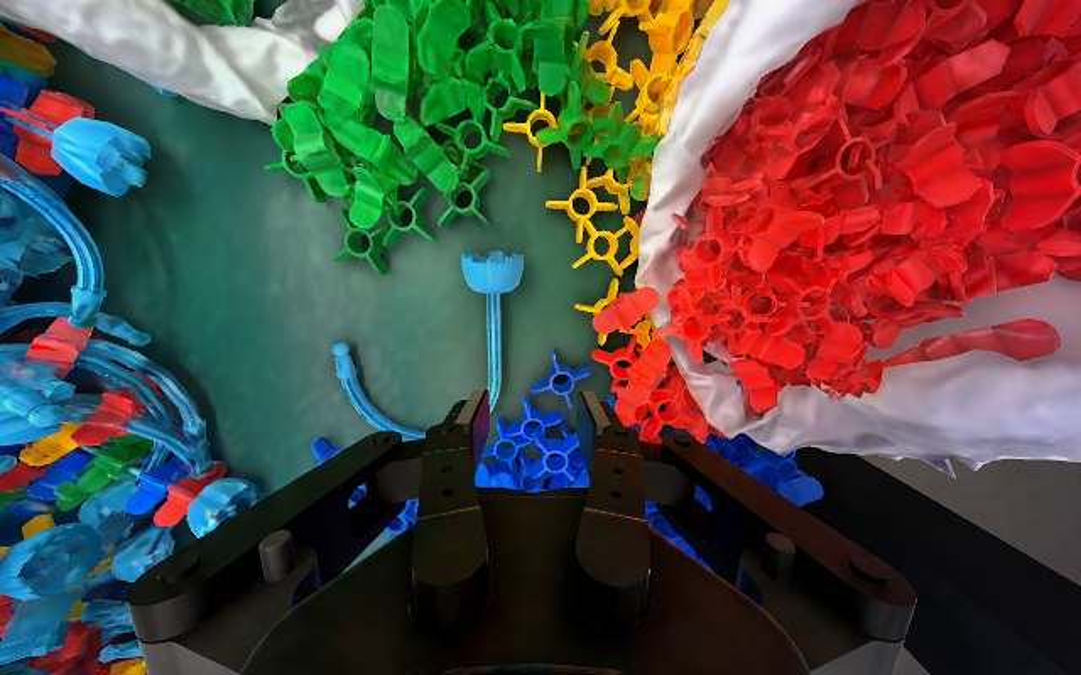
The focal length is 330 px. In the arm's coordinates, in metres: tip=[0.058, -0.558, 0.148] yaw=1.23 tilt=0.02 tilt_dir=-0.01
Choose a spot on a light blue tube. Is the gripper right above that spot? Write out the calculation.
Light blue tube: pixel (490, 282)
Going straight down, the gripper lands at: (533, 342)
Error right in the image ≈ -0.032 m
Error up in the image ≈ 0.053 m
Image right, in the arm's axes = (cos(yaw), sin(yaw)) = (cos(1.23), sin(1.23)) = (0.334, 0.942)
Image up, in the arm's axes = (-sin(yaw), cos(yaw)) = (-0.942, 0.334)
Move = error right · image right + error up · image up = -0.032 · (0.334, 0.942) + 0.053 · (-0.942, 0.334) = (-0.061, -0.012) m
Target = tip + move = (0.058, -0.558) + (-0.061, -0.012) = (-0.003, -0.570) m
Length of the move = √((-0.061)² + (-0.012)²) = 0.062 m
Lined up (within 0.02 m)? 0.062 ≥ 0.02, so no
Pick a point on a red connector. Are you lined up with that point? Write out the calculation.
Red connector: pixel (814, 314)
Going straight down, the gripper lands at: (533, 342)
Error right in the image ≈ 0.183 m
Error up in the image ≈ 0.040 m
Image right, in the arm's axes = (cos(yaw), sin(yaw)) = (cos(1.23), sin(1.23)) = (0.334, 0.942)
Image up, in the arm's axes = (-sin(yaw), cos(yaw)) = (-0.942, 0.334)
Move = error right · image right + error up · image up = 0.183 · (0.334, 0.942) + 0.040 · (-0.942, 0.334) = (0.023, 0.186) m
Target = tip + move = (0.058, -0.558) + (0.023, 0.186) = (0.081, -0.372) m
Length of the move = √(0.023² + 0.186²) = 0.187 m
Lined up (within 0.02 m)? 0.187 ≥ 0.02, so no
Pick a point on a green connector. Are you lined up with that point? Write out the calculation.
Green connector: pixel (461, 186)
Going straight down, the gripper lands at: (533, 342)
Error right in the image ≈ -0.056 m
Error up in the image ≈ 0.125 m
Image right, in the arm's axes = (cos(yaw), sin(yaw)) = (cos(1.23), sin(1.23)) = (0.334, 0.942)
Image up, in the arm's axes = (-sin(yaw), cos(yaw)) = (-0.942, 0.334)
Move = error right · image right + error up · image up = -0.056 · (0.334, 0.942) + 0.125 · (-0.942, 0.334) = (-0.136, -0.011) m
Target = tip + move = (0.058, -0.558) + (-0.136, -0.011) = (-0.078, -0.569) m
Length of the move = √((-0.136)² + (-0.011)²) = 0.136 m
Lined up (within 0.02 m)? 0.136 ≥ 0.02, so no
